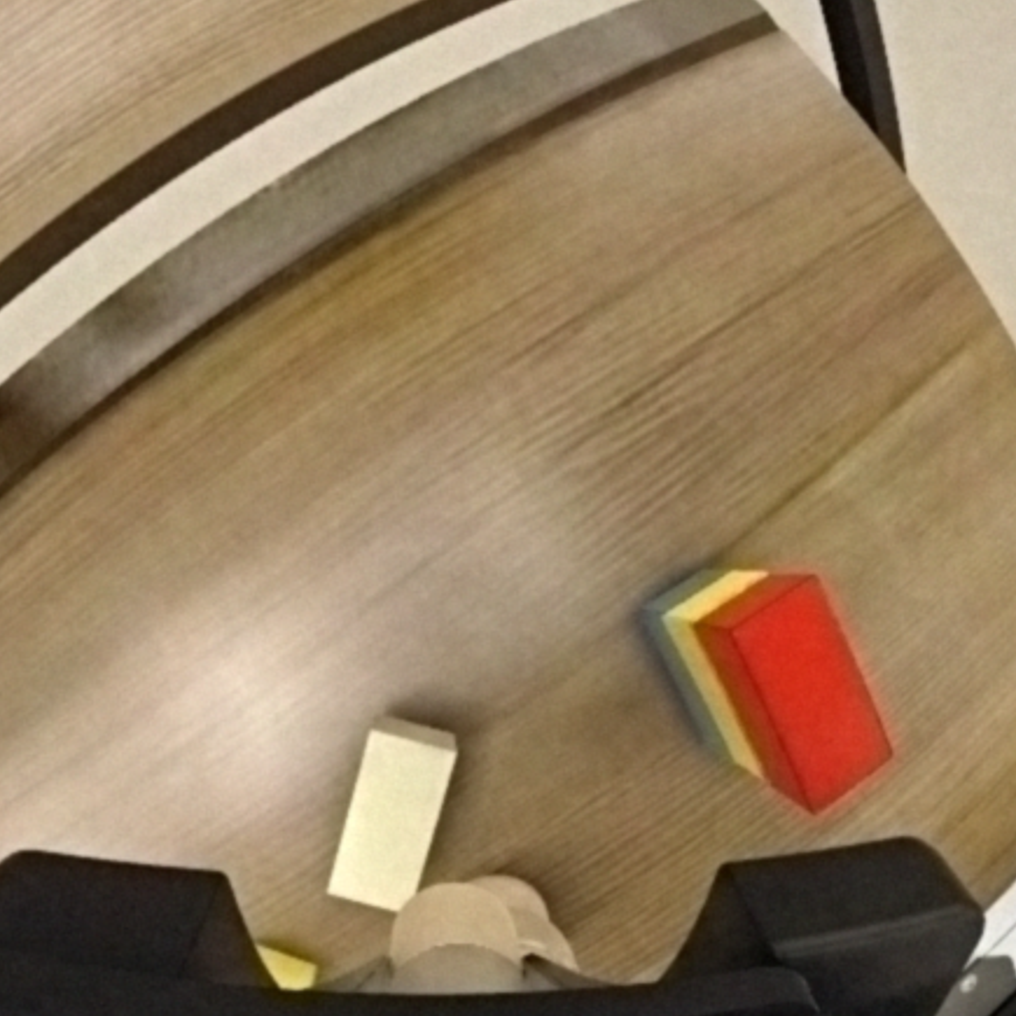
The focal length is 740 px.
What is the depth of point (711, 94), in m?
0.272
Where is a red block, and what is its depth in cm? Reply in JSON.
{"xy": [778, 706], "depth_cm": 17.8}
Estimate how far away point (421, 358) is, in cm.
26.7
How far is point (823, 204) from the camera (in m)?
0.272
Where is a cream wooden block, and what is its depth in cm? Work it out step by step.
Location: (388, 790)
Endpoints: (350, 802), (436, 826)
Size in pixels = sqrt((436 - 350)^2 + (826 - 802)^2) = 89 px
True size: about 3.0 cm
Distance = focal length * true size / size in pixels = 740 * 3.0 / 89 = 24.9 cm
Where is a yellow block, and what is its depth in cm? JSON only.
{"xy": [690, 641], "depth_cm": 21.7}
